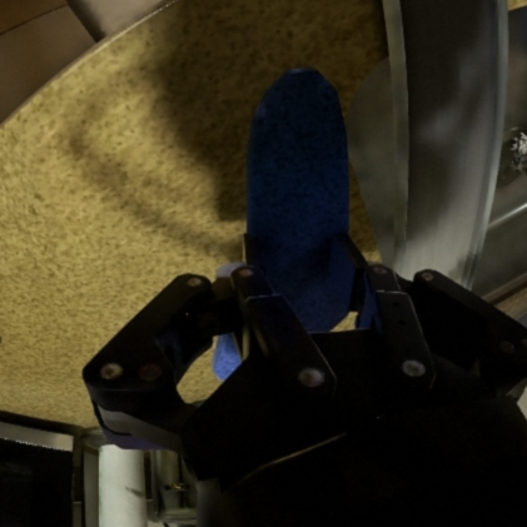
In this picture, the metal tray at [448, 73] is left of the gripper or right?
From the hand's current position, the metal tray is to the right.
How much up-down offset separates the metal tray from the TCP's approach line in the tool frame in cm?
In the eye-in-hand camera, the up/down gap between the gripper's aim and the metal tray is 9.6 cm up.
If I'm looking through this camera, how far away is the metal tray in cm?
From the viewpoint of this photo, the metal tray is 18.2 cm away.
